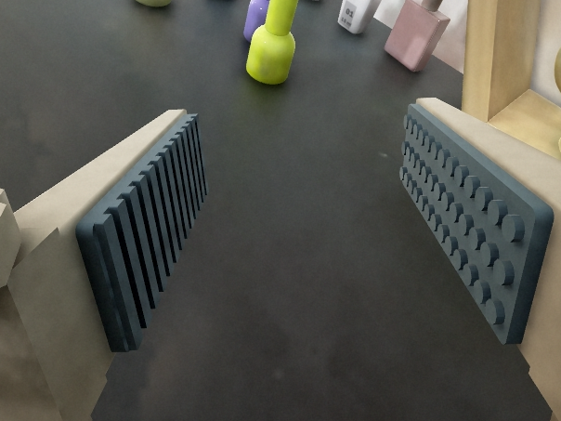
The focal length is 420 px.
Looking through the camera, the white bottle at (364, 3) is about 35.1 centimeters away.
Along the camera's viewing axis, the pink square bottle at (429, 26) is 32.7 centimeters out.
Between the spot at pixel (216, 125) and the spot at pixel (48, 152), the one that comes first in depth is the spot at pixel (48, 152).
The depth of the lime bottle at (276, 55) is 27.2 centimeters.
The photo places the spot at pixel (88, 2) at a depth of 30.3 centimeters.
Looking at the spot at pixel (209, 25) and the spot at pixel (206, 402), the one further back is the spot at pixel (209, 25).
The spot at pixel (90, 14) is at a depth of 29.3 centimeters.
